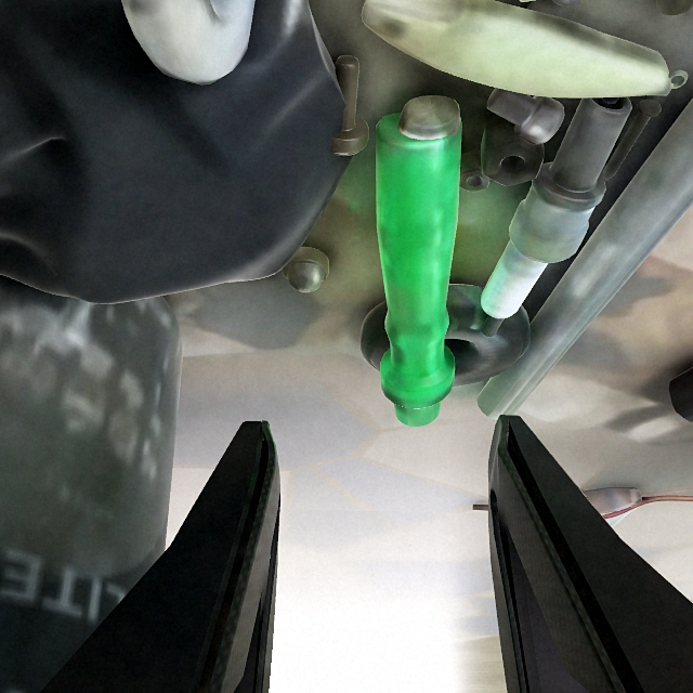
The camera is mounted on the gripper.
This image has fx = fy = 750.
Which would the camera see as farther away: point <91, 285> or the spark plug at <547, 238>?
The spark plug at <547, 238>, it's more distant.
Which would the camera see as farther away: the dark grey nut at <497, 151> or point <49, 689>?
The dark grey nut at <497, 151>, it's more distant.
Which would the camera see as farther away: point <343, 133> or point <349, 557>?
Point <349, 557>, it's more distant.
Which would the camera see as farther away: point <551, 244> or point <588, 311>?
Point <588, 311>, it's more distant.
